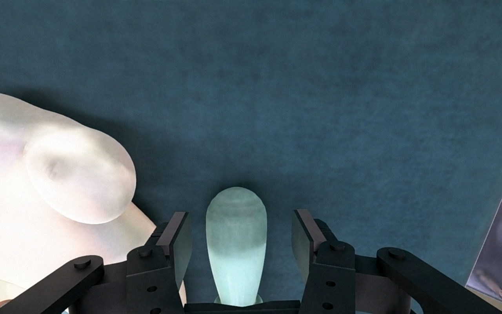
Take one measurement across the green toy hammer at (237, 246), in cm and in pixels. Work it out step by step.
Physical size: about 2.9 cm
Edges: (207, 246), (265, 246)
Size in the image = 265 - 207 = 58 px
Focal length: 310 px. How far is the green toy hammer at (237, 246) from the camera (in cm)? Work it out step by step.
Distance from the camera = focal length * physical size / size in the image = 310 * 2.9 / 58 = 15.5 cm
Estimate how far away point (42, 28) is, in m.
0.14
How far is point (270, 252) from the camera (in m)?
0.19
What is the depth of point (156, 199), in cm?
17.2
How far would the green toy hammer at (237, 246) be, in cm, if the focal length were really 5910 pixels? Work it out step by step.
Distance from the camera = focal length * physical size / size in the image = 5910 * 2.9 / 58 = 295.5 cm
